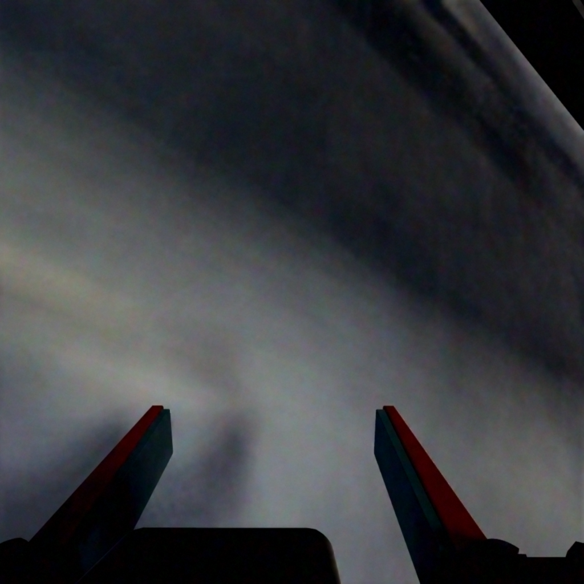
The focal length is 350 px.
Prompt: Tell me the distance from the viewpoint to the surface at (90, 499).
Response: 9.0 cm

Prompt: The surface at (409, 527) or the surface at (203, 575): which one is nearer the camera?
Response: the surface at (203, 575)

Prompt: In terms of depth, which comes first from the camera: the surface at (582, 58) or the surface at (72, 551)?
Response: the surface at (72, 551)

